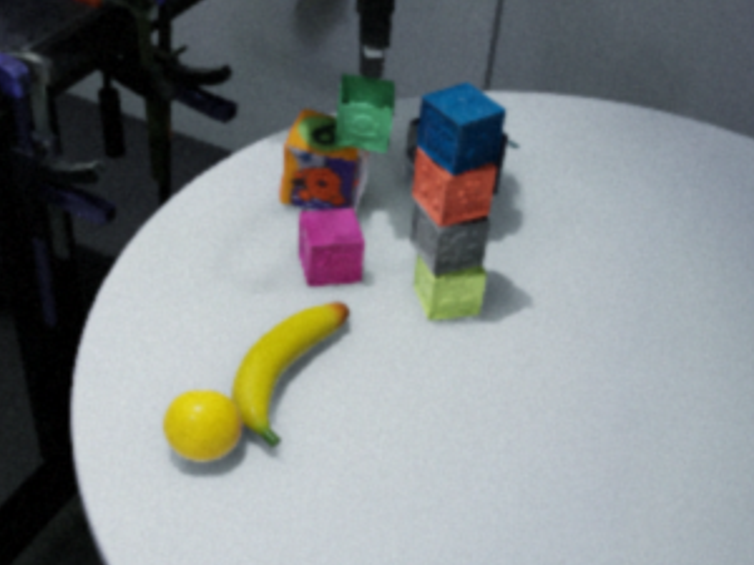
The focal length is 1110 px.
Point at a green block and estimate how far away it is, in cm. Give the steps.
Location: (355, 106)
Edge pixels: (337, 109), (392, 117)
Apparent span = sqrt((392 - 337)**2 + (117 - 109)**2) = 56 px
True span ~ 5.5 cm
Depth = focal length * true span / apparent span = 1110 * 5.5 / 56 = 109.0 cm
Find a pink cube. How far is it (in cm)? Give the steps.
Location: (345, 242)
Edge pixels: (331, 208), (331, 286)
Apparent span = 286 - 208 = 78 px
True span ~ 7.7 cm
Depth = focal length * true span / apparent span = 1110 * 7.7 / 78 = 109.6 cm
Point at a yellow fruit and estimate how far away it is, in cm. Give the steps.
Location: (207, 418)
Edge pixels: (163, 425), (240, 425)
Apparent span = 240 - 163 = 77 px
True span ~ 5.9 cm
Depth = focal length * true span / apparent span = 1110 * 5.9 / 77 = 85.1 cm
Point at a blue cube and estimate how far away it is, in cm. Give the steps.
Location: (461, 146)
Edge pixels: (461, 82), (461, 172)
Apparent span = 172 - 82 = 90 px
True span ~ 8.2 cm
Depth = focal length * true span / apparent span = 1110 * 8.2 / 90 = 101.1 cm
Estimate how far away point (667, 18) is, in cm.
192.5
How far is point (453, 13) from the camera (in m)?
2.07
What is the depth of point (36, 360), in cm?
149.3
